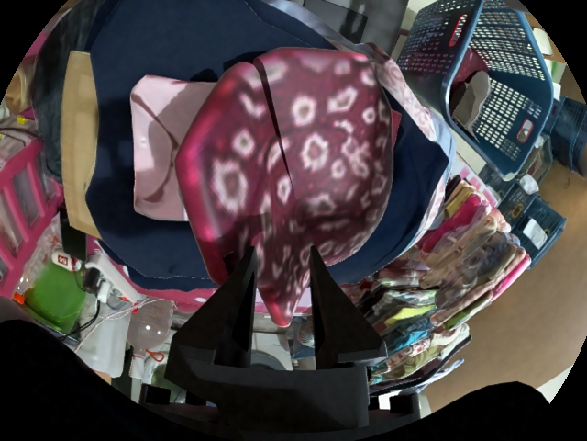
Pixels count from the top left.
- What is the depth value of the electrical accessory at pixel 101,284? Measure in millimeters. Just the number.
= 365
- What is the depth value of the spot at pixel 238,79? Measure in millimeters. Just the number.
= 109
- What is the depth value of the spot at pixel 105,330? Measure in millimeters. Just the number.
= 368
